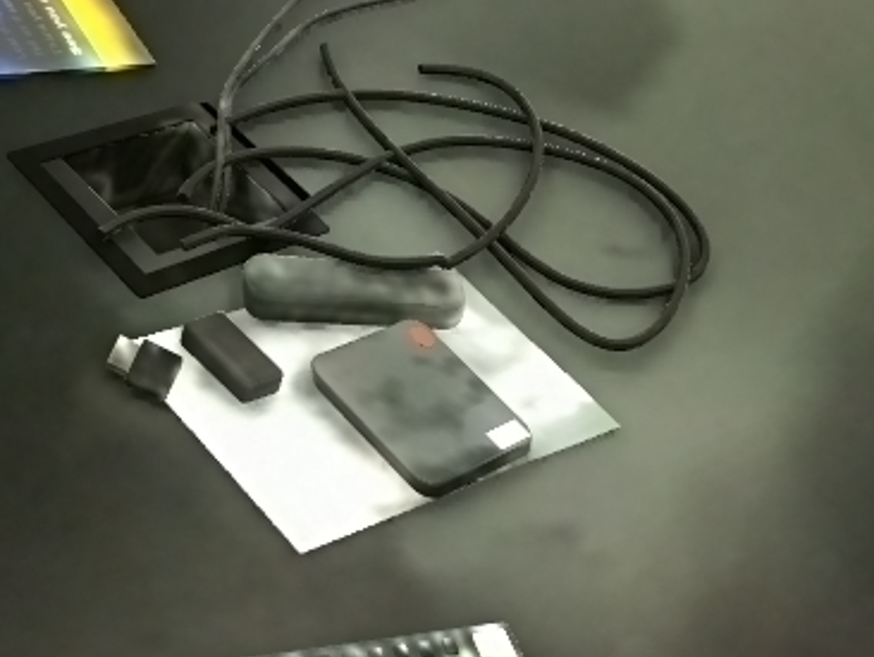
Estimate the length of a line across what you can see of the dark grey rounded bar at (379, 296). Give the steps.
True size ≈ 11.2 cm
Edges: (241, 285), (465, 303)
Apparent size = √((465 − 241)² + (303 − 285)²) = 225 px
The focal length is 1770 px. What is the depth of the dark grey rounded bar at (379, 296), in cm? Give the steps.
Depth = focal length × true size / apparent size = 1770 × 11.2 / 225 = 88.1 cm
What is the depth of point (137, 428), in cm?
75.1
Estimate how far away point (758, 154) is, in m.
1.065
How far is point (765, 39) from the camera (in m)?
1.187
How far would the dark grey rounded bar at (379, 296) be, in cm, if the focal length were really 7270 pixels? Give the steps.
Depth = focal length × true size / apparent size = 7270 × 11.2 / 225 = 361.9 cm
